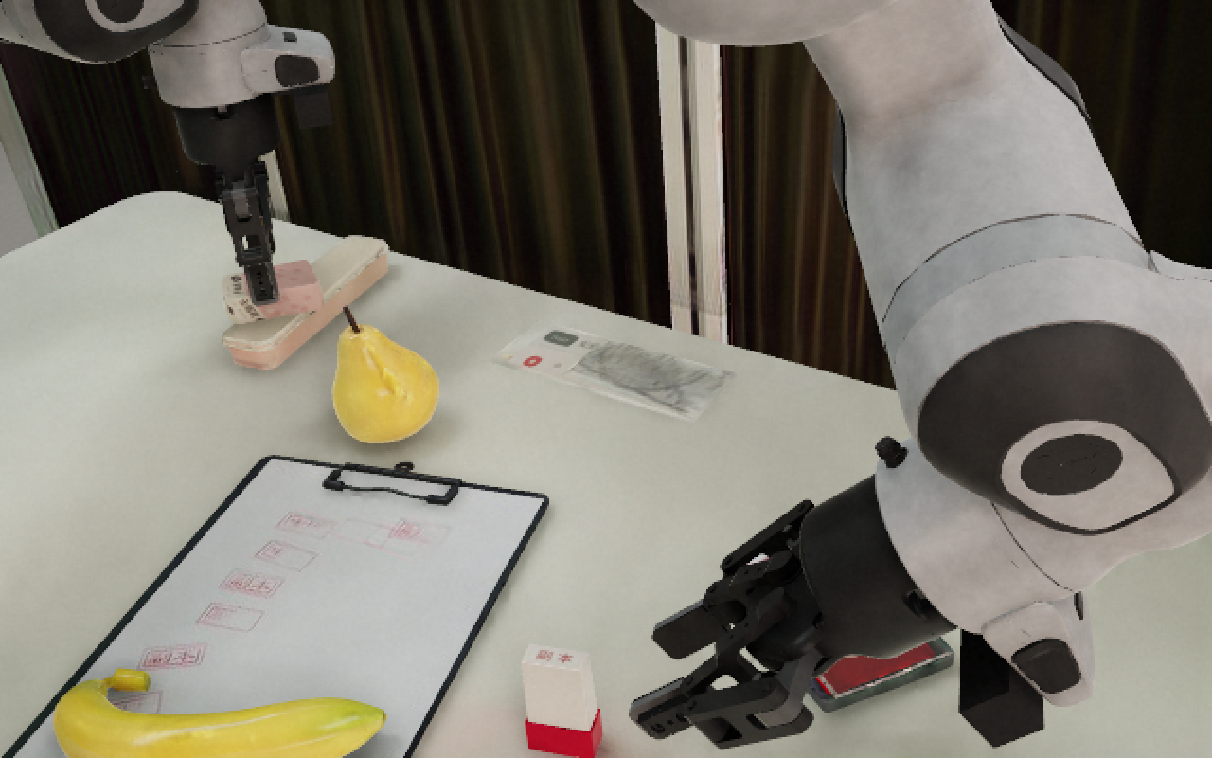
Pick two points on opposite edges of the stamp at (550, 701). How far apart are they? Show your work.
Real span ~ 3.6 cm
Endpoints: (526, 703), (594, 699)
Apparent span = sqrt((594 - 526)**2 + (703 - 699)**2) = 68 px
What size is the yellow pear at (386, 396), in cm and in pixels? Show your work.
Real span ~ 7.7 cm
Endpoints: (337, 362), (425, 423)
Apparent span = sqrt((425 - 337)**2 + (423 - 362)**2) = 107 px
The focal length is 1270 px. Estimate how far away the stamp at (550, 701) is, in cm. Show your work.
Depth = focal length * real span / apparent span = 1270 * 3.6 / 68 = 67.2 cm
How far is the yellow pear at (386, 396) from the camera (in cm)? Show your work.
Depth = focal length * real span / apparent span = 1270 * 7.7 / 107 = 91.4 cm
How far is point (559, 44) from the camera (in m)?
1.130
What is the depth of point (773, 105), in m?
1.070
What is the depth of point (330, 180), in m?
1.328
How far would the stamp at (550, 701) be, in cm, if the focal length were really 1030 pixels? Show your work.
Depth = focal length * real span / apparent span = 1030 * 3.6 / 68 = 54.5 cm
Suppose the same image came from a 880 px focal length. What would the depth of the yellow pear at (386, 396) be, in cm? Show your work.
Depth = focal length * real span / apparent span = 880 * 7.7 / 107 = 63.3 cm
